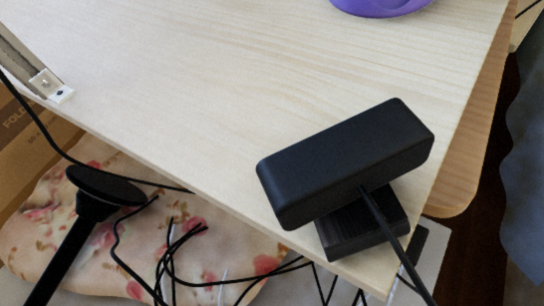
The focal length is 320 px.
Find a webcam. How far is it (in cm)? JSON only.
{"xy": [325, 178], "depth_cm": 13.4}
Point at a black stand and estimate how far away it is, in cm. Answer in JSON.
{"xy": [93, 186], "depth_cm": 39.8}
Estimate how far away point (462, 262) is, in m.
0.790
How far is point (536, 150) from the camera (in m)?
0.479
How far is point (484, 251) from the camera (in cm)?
79.7
